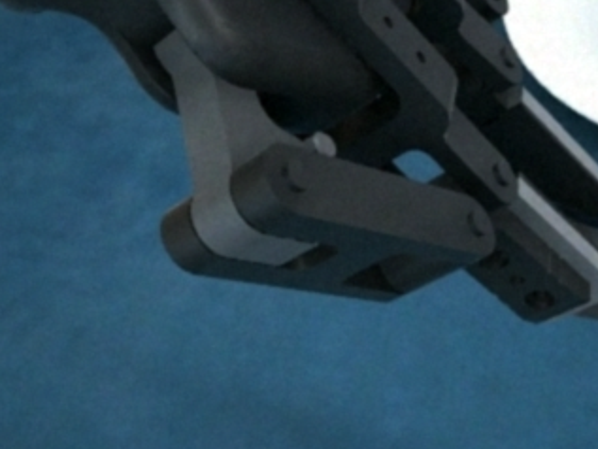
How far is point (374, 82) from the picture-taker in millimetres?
200

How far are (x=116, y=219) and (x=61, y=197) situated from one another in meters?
0.030

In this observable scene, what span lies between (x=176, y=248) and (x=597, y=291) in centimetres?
10.5

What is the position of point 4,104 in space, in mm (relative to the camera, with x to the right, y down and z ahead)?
(-132, -54, 513)

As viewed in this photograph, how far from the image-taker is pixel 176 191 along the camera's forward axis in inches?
17.91

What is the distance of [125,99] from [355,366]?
18.6 cm

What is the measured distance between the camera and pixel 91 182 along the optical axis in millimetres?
468

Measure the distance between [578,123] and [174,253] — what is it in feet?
0.975

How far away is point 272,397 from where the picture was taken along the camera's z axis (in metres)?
0.379

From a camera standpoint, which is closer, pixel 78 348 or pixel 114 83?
pixel 78 348

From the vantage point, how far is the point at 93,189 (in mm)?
465

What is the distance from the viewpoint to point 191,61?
180 mm

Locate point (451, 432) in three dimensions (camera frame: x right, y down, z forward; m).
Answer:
(0.050, 0.068, 0.356)

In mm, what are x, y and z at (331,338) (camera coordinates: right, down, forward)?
(11, 40, 391)

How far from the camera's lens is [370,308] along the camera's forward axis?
39.6 cm

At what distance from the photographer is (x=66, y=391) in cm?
39.7

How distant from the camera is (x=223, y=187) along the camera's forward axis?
0.169 meters

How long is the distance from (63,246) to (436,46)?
0.239 m

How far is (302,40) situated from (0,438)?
0.822 feet
